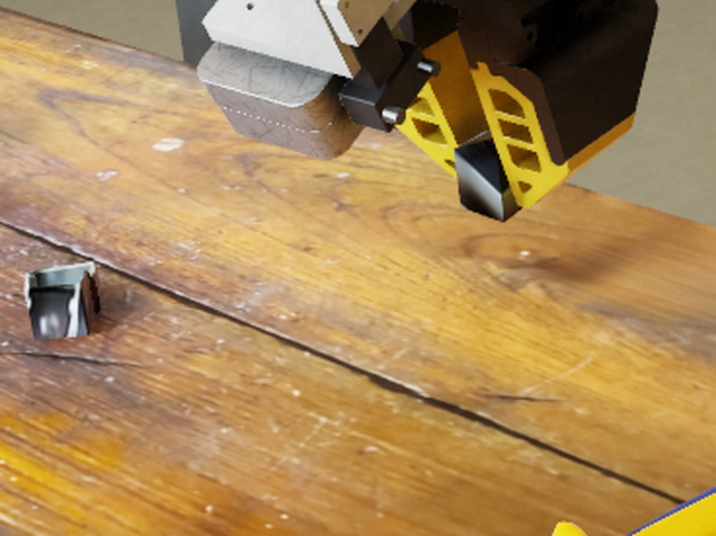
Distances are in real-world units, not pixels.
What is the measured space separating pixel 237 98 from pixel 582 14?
0.344 feet

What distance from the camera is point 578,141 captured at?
533 mm

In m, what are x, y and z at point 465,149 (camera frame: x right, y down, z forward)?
(0.032, -0.035, 0.556)

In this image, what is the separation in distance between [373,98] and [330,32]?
2.5 cm

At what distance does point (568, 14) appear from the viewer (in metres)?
0.522

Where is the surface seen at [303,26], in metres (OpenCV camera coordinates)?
(-0.013, -0.059, 0.459)

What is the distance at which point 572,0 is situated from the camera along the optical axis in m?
0.523

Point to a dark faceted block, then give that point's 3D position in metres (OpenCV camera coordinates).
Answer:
(494,190), at (0.041, -0.023, 0.558)

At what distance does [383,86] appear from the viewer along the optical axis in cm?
47.3

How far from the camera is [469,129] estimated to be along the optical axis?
1.848 feet

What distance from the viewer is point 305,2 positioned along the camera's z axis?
17.70 inches

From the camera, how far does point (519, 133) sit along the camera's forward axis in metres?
0.542

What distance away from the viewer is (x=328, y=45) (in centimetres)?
46.0
